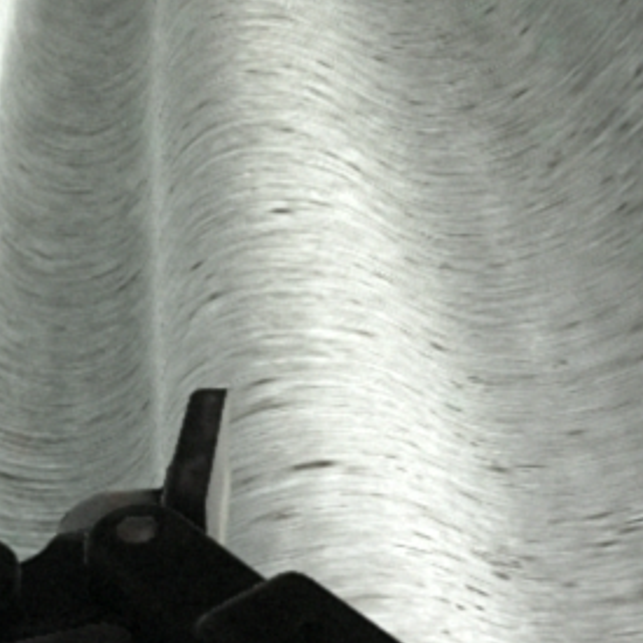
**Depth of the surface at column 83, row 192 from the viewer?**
464 millimeters

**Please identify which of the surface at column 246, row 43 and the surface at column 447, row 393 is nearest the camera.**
the surface at column 447, row 393

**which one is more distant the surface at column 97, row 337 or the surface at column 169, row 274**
the surface at column 97, row 337

